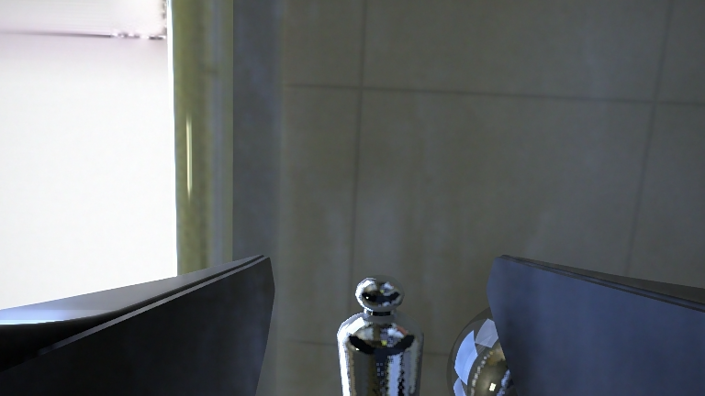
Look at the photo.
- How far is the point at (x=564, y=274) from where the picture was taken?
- The point at (x=564, y=274) has a depth from the camera of 7.1 cm.
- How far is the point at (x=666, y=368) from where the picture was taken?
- The point at (x=666, y=368) has a depth from the camera of 4.9 cm.
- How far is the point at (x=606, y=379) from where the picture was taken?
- The point at (x=606, y=379) has a depth from the camera of 6.0 cm.
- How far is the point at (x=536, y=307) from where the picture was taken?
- The point at (x=536, y=307) has a depth from the camera of 8.0 cm.
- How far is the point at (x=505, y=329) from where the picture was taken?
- The point at (x=505, y=329) has a depth from the camera of 9.6 cm.
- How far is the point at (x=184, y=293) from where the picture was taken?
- The point at (x=184, y=293) has a depth from the camera of 5.4 cm.
